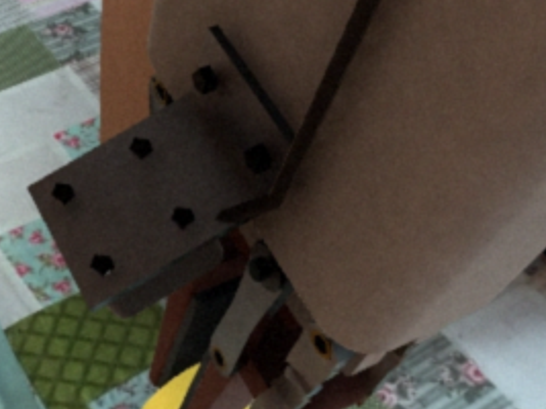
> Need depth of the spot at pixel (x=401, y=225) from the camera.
about 131 millimetres
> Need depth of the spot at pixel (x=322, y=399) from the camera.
about 210 millimetres
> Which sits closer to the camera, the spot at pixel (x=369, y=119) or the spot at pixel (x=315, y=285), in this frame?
the spot at pixel (x=369, y=119)
